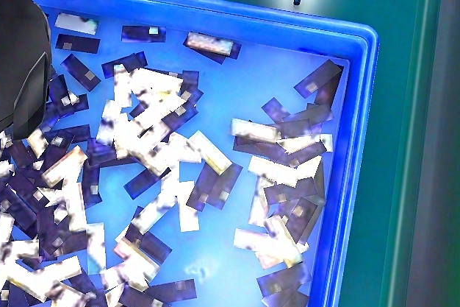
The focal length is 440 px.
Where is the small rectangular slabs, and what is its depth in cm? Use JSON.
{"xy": [313, 176], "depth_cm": 29.5}
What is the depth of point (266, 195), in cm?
29.4
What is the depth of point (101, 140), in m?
0.311
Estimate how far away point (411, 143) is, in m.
0.302
